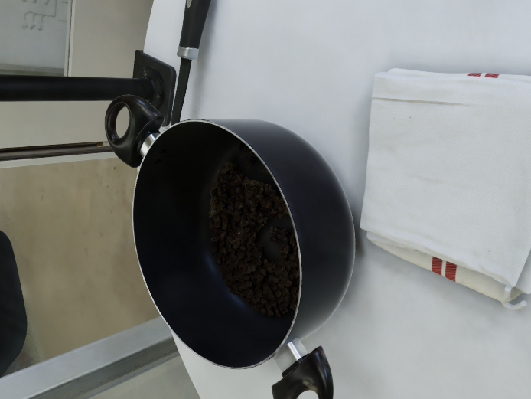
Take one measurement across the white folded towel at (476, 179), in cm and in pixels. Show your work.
Real size ≈ 16.9 cm
Edges: (467, 287), (486, 72)
Size in the image = sqrt((486 - 467)^2 + (287 - 72)^2) = 216 px
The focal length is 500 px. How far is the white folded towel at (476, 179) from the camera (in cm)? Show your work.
Depth = focal length * real size / size in the image = 500 * 16.9 / 216 = 39.1 cm
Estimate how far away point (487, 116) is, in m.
0.367
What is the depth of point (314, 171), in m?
0.445
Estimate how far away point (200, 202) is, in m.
0.613
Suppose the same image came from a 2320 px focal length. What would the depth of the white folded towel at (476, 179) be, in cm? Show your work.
Depth = focal length * real size / size in the image = 2320 * 16.9 / 216 = 181.5 cm
